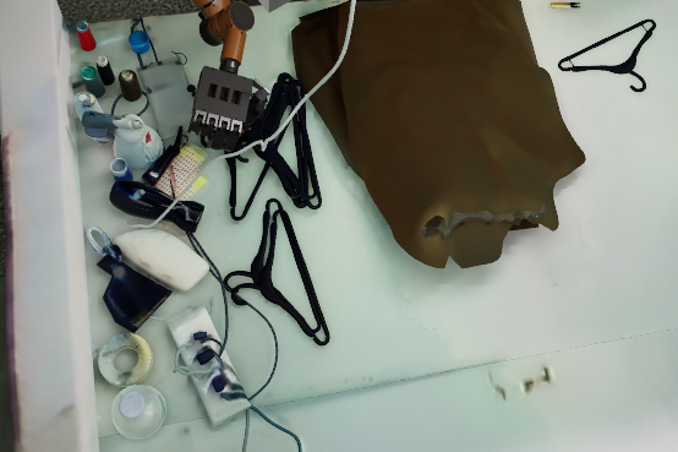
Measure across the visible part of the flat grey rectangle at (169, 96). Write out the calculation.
Physical size ≈ 10.6 cm
Edge pixels: (149, 104), (188, 90)
Size in the image = √((188 - 149)² + (104 - 90)²) = 41 px
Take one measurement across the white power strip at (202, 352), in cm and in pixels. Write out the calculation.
Physical size ≈ 26.7 cm
Edge pixels: (184, 312), (232, 417)
Size in the image = √((232 - 184)² + (417 - 312)²) = 115 px
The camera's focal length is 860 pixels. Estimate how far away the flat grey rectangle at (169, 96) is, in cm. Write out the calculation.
Depth = focal length · physical size / size in the image = 860 · 10.6 / 41 = 222.3 cm
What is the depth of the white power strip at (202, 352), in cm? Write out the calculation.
Depth = focal length · physical size / size in the image = 860 · 26.7 / 115 = 199.7 cm
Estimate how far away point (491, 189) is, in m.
2.137
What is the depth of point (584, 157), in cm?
227.6
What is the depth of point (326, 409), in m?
1.981
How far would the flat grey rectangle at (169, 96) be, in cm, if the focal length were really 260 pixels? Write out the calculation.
Depth = focal length · physical size / size in the image = 260 · 10.6 / 41 = 67.2 cm
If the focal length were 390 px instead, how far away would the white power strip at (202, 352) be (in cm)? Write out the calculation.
Depth = focal length · physical size / size in the image = 390 · 26.7 / 115 = 90.5 cm
